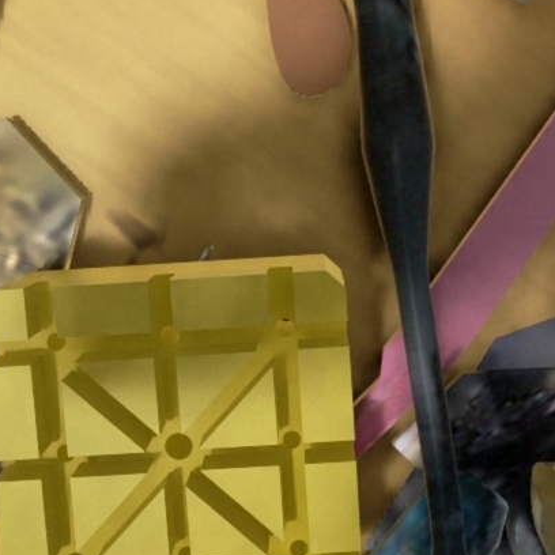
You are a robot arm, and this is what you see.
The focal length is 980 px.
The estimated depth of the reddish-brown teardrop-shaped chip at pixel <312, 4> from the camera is 7 inches.
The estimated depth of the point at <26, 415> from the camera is 6 inches.
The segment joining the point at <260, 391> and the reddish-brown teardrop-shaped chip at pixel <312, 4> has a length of 3 inches.
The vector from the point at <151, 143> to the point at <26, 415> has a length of 2 inches.
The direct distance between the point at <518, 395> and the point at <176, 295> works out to 3 inches.
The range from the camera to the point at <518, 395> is 7 inches.
